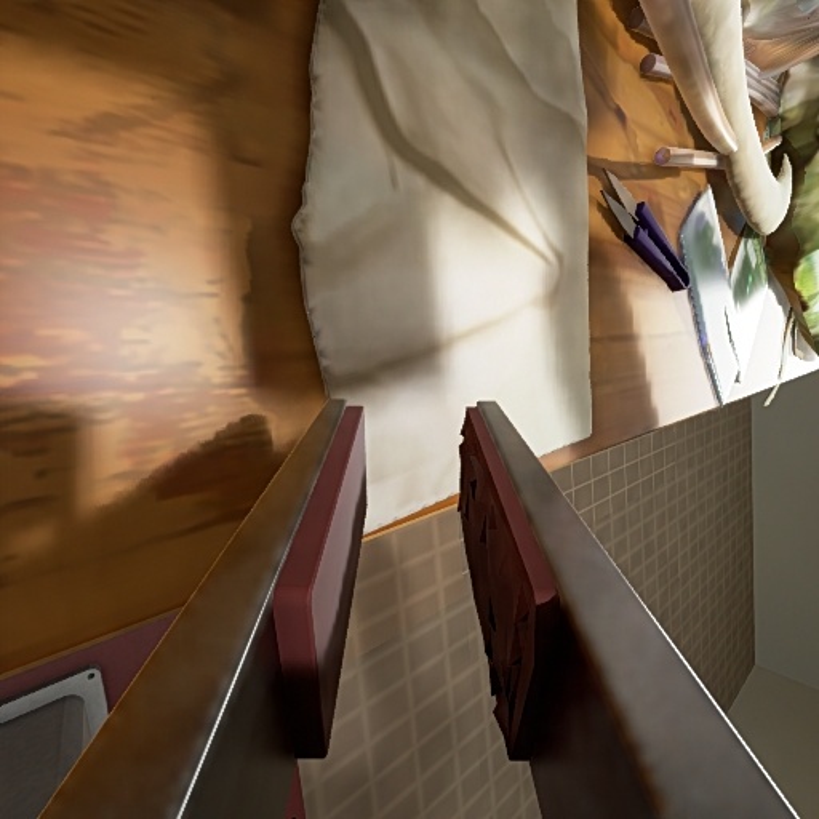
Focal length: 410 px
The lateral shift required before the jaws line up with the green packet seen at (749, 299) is 288mm right.
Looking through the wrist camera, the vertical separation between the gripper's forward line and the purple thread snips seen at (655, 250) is 35mm up.
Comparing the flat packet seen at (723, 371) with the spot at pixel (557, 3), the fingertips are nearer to the spot at pixel (557, 3).
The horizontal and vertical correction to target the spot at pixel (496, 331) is 33mm right and 6mm up.
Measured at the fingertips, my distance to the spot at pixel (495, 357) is 91mm.
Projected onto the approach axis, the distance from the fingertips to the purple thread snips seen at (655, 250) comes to 177mm.
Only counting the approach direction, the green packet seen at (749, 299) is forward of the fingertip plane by 290mm.
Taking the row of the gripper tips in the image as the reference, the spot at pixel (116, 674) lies below it.
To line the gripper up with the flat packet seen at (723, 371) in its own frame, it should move 239mm right and 52mm down.
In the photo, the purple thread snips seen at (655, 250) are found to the right of the gripper.
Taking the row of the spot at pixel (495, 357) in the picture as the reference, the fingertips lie below it.
